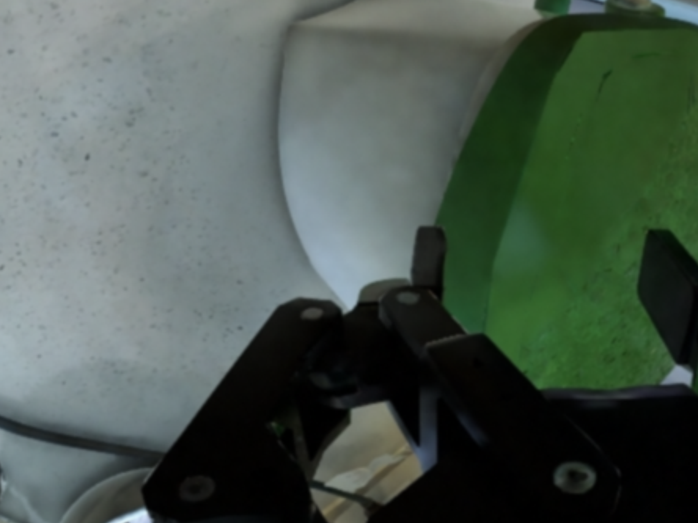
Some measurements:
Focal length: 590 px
**Given 200 millimeters, is the surface at (363, 231) nearer the camera than that? True or false?**
False

**Estimate the camera's range to the surface at (356, 365). I need it in mm.**
115 millimeters

**What depth does the camera see the surface at (637, 237) at? I need it in mm.**
207 millimeters

**What's the spatial distance between the surface at (363, 231) and the surface at (637, 237)? I need it in mm.**
130 millimeters

**please estimate depth for the surface at (648, 226)
I need it in mm.**
207 millimeters

**Given 100 millimeters, is the surface at (584, 517) nearer the camera than that? True or false?**
True

